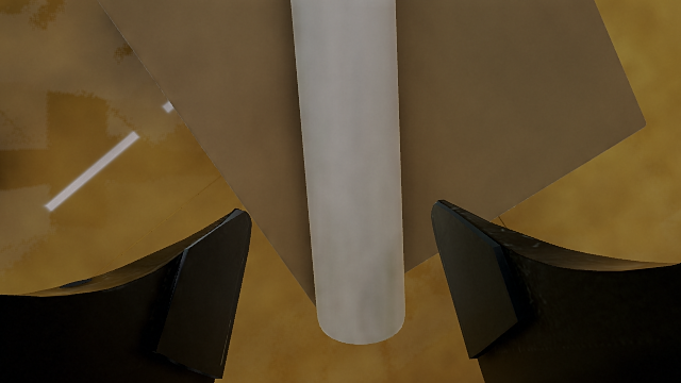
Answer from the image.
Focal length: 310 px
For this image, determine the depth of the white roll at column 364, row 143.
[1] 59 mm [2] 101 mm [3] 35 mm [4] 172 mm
4
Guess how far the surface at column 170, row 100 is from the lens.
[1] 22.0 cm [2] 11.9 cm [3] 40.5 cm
1
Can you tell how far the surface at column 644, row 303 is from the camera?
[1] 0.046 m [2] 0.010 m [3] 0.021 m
1
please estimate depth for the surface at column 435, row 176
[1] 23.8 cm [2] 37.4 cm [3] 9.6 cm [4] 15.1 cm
1
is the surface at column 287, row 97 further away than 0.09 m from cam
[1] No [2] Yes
2
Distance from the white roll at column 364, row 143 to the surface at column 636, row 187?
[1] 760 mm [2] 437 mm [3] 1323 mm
2
